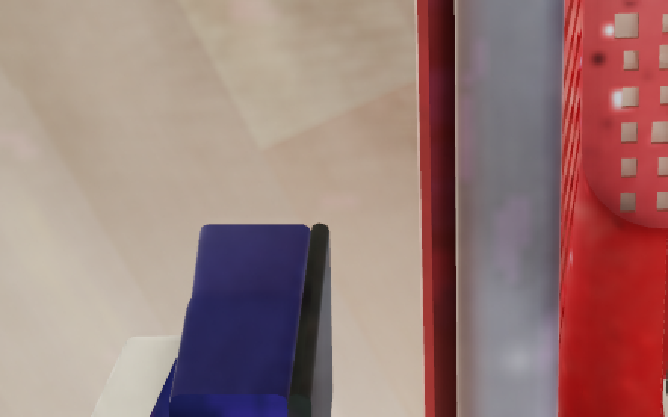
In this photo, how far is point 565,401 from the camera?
291mm

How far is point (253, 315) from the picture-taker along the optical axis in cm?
15.6

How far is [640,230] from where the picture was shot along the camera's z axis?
34.3 centimetres

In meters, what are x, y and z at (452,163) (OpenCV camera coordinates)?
(0.012, -0.004, 0.186)

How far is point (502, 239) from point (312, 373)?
3.8 cm

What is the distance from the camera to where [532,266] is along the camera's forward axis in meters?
0.181

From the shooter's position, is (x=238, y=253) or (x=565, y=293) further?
(x=565, y=293)

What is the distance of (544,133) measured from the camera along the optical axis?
175 millimetres

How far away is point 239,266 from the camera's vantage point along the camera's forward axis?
165 mm

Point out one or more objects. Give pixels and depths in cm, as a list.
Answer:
- basket [516, 231]: 17.9 cm

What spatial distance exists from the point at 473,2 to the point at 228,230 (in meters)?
0.031

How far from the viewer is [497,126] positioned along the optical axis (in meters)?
0.175

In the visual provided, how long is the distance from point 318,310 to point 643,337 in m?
0.169

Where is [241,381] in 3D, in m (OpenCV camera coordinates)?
(-0.007, 0.014, 0.146)

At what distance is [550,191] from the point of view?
178 mm

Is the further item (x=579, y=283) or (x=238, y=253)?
(x=579, y=283)
